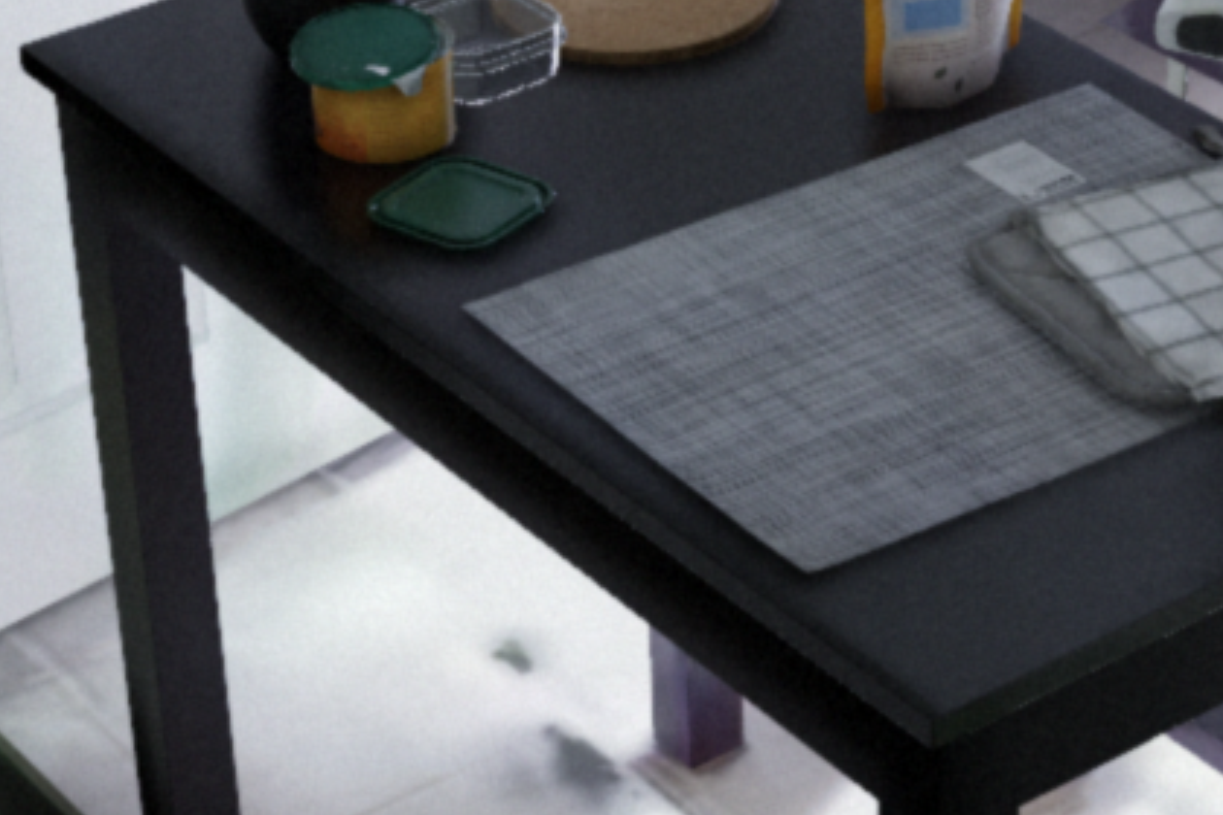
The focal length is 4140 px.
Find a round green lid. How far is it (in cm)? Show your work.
Pixel: (409, 42)
Endpoints: (291, 46), (438, 46)
Span in pixels = 438 − 291 = 147 px
True span ≈ 8.9 cm
Depth = focal length × true span / span in pixels = 4140 × 8.9 / 147 = 250.7 cm
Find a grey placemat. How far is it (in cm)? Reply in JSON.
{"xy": [854, 435], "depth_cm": 216.8}
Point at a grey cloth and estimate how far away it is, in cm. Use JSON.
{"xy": [1073, 327], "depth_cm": 223.9}
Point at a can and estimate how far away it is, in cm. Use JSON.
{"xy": [403, 109], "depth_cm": 241.3}
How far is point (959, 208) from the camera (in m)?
2.374
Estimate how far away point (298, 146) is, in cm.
245.2
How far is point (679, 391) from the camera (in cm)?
220.8
